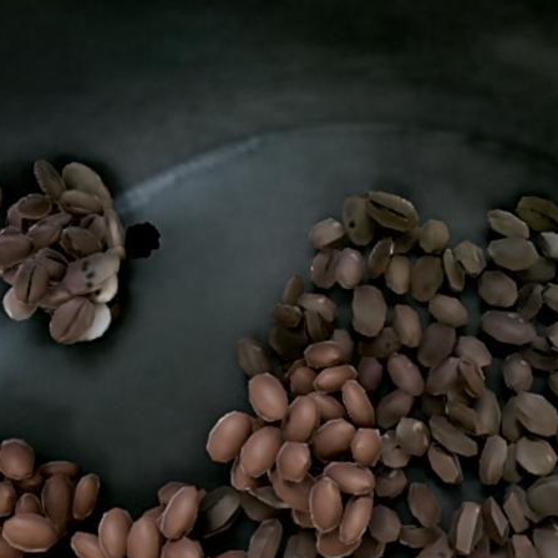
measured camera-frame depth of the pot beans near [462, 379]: 5 in
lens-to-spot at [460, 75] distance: 5 in
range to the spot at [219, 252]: 6 in
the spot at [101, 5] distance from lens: 5 in
